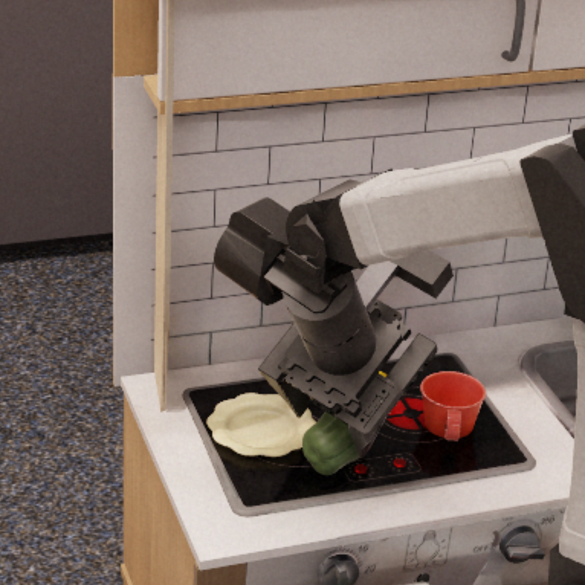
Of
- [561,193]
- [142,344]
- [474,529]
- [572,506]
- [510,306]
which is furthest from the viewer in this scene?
[510,306]

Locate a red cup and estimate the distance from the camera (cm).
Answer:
[449,391], 154.6 cm

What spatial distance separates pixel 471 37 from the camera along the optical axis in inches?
57.14

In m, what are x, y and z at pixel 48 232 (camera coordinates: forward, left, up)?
(2.775, 0.396, 0.096)

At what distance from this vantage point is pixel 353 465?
1.476 m

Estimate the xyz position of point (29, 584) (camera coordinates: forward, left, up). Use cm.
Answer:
(212.2, 32.8, -36.4)

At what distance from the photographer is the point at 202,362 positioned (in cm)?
160.4

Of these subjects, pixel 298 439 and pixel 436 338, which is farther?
pixel 436 338

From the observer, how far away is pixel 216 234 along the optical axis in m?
1.537

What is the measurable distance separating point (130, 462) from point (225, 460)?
0.538 ft

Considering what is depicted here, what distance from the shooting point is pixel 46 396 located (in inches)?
97.57

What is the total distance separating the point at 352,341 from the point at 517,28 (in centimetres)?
31.2

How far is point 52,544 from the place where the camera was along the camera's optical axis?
219.1 centimetres

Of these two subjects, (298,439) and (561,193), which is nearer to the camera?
(561,193)

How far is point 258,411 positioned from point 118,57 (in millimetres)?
343

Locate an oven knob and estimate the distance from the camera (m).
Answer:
[523, 550], 1.448 m

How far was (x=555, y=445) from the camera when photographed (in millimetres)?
1525

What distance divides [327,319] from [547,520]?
0.311m

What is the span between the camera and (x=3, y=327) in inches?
103.62
